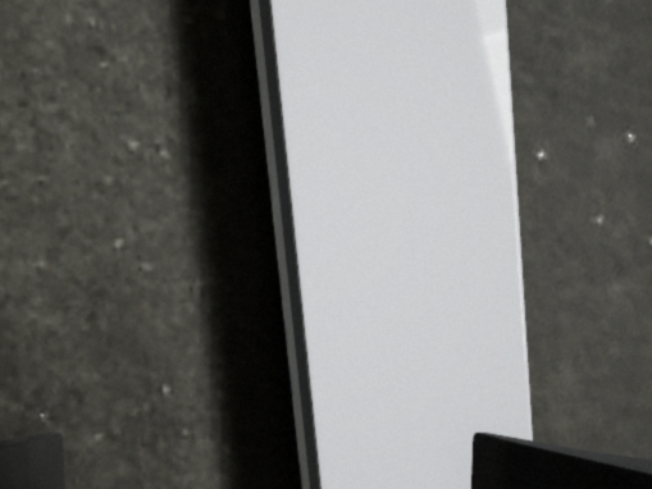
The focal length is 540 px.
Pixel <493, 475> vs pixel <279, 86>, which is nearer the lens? pixel <493, 475>
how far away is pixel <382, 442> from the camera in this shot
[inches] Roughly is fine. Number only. 7
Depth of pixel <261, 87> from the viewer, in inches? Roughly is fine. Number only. 7
